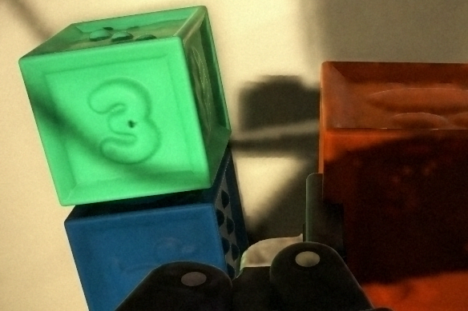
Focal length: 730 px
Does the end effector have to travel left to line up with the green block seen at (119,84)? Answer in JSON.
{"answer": true}
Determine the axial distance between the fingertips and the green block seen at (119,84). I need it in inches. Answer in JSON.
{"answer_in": 3.2}
